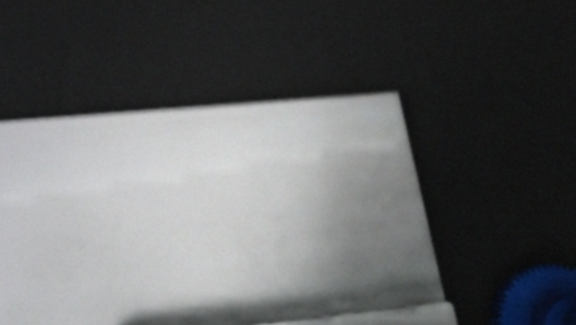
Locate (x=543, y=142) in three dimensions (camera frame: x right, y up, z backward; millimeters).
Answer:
(143, 11, -218)

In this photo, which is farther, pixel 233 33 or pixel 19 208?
pixel 233 33

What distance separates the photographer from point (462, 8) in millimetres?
251

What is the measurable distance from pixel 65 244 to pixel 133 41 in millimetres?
120

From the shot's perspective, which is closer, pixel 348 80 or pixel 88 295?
pixel 88 295

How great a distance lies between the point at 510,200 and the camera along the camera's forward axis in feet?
0.68

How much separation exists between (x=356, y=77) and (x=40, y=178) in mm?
174

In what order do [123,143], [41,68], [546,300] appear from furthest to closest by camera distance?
[41,68] > [123,143] > [546,300]

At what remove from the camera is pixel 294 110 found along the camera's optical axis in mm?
216

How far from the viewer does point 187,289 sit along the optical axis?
0.18 m

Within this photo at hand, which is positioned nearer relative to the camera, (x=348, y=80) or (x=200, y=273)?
(x=200, y=273)

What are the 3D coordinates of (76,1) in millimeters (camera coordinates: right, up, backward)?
(-128, 97, -248)

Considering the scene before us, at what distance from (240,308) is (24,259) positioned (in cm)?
10.1

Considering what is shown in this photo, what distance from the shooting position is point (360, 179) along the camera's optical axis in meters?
0.20

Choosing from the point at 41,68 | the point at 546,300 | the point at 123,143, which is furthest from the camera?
the point at 41,68

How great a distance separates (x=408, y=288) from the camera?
0.18 metres

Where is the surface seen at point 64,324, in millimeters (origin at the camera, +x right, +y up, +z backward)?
(-97, -70, -177)

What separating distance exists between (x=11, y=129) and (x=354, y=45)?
0.19 metres

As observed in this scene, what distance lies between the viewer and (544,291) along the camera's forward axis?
0.18 m

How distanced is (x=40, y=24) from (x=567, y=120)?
0.31 m

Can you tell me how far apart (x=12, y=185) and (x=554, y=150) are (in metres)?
0.28

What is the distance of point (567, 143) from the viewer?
21.8cm

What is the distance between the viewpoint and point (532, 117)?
224 millimetres
